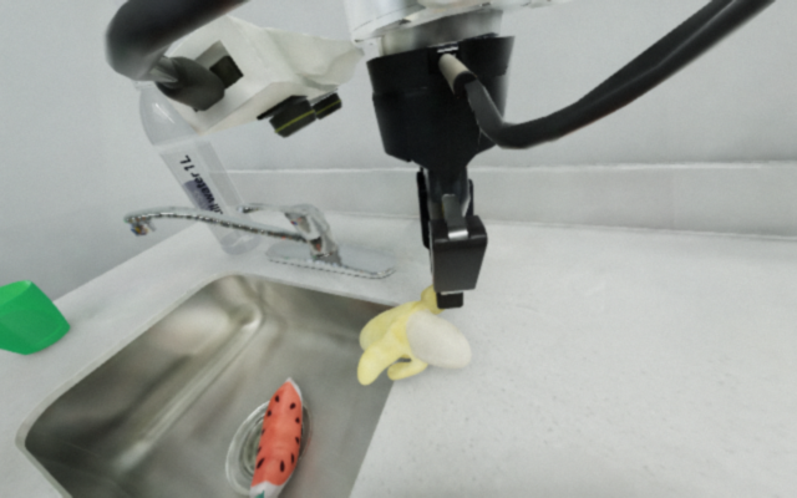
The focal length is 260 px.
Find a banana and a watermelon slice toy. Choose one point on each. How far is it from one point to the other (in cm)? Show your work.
Banana: at (435, 341), depth: about 21.3 cm
Watermelon slice toy: at (277, 423), depth: about 33.7 cm
Difference in the image plane: about 24.4 cm
Depth difference = 33.7 - 21.3 = 12.4 cm
Total distance = sqrt(difference in the image plane^2 + depth difference^2) = sqrt(24.4^2 + 12.4^2) = 27.4 cm
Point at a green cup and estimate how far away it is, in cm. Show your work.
Pixel: (37, 316)
Opposite edges: (34, 285), (34, 352)
Span in pixels = 352 - 285 = 67 px
True span: about 9.1 cm
Depth = focal length * true span / span in pixels = 260 * 9.1 / 67 = 35.3 cm
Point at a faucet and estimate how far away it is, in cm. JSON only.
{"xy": [306, 257], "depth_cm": 41.6}
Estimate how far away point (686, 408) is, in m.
0.199
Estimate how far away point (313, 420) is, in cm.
37.5
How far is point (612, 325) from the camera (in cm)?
26.3
